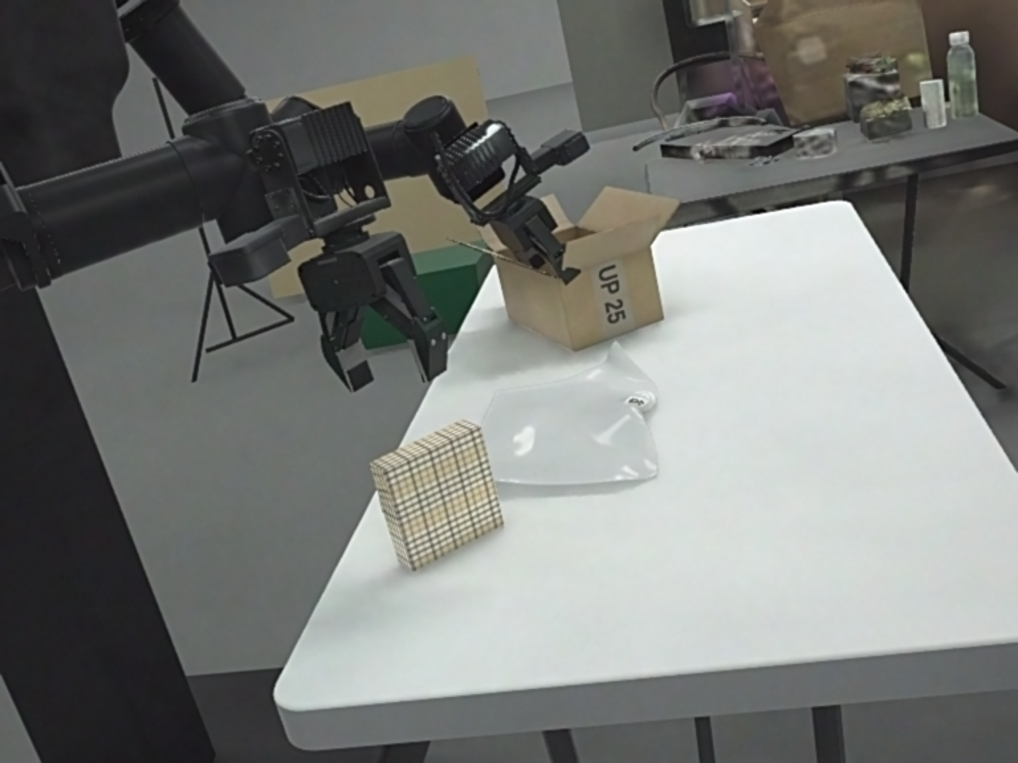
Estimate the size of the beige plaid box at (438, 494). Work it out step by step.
True size ≈ 10.4 cm
Edge pixels: (385, 519), (491, 470)
Apparent size = √((491 − 385)² + (519 − 470)²) = 117 px
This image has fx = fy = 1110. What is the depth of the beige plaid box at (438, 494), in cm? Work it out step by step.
Distance from the camera = focal length × true size ÷ apparent size = 1110 × 10.4 ÷ 117 = 98.7 cm
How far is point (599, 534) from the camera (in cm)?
96.8
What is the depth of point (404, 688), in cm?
82.1
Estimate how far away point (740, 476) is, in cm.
101.0
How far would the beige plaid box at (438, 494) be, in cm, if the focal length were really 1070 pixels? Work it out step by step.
Distance from the camera = focal length × true size ÷ apparent size = 1070 × 10.4 ÷ 117 = 95.1 cm
